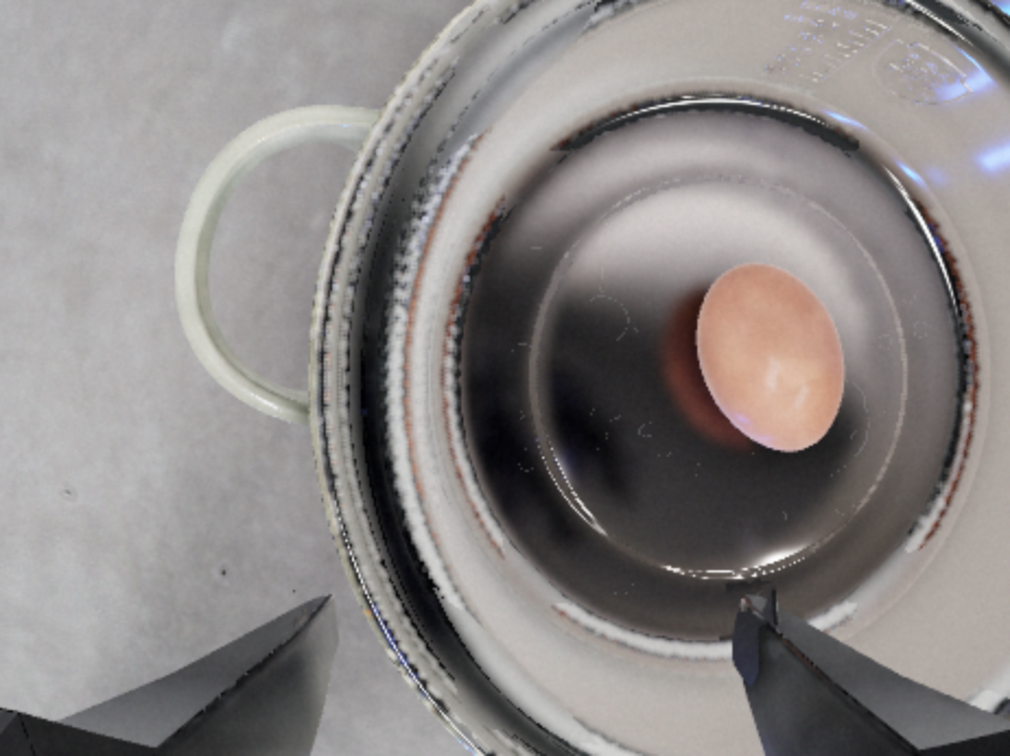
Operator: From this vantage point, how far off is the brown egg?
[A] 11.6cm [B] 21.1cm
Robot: [B] 21.1cm
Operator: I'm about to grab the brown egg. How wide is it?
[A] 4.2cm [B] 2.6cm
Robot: [A] 4.2cm
